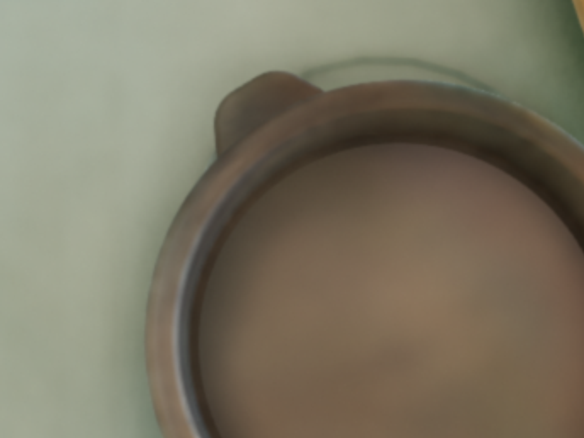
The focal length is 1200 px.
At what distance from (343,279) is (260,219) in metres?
0.013

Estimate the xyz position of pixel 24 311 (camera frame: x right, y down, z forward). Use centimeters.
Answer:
(-4.0, 1.4, 17.8)

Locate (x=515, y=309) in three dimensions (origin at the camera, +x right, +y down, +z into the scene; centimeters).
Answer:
(2.9, 1.2, 15.6)

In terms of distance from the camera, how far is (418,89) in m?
0.153

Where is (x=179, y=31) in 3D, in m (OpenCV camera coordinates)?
(-0.018, -0.029, 0.188)

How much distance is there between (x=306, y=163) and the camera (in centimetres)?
15.8

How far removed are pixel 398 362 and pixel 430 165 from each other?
0.086 ft

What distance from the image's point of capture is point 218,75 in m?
0.187

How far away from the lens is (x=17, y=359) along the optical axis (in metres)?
0.176

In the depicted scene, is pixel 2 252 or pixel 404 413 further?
pixel 2 252

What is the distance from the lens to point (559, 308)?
156 millimetres

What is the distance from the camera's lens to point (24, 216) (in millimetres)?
180

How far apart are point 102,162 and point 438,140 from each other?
54 millimetres

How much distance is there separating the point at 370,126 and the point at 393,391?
0.112 feet

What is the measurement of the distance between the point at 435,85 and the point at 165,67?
0.166 ft

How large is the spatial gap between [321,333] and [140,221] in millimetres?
41

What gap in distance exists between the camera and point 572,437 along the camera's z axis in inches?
6.02

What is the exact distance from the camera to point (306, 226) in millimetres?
156

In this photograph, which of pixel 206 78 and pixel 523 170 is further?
pixel 206 78

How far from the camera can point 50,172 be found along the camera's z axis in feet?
0.597

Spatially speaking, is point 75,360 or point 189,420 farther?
point 75,360
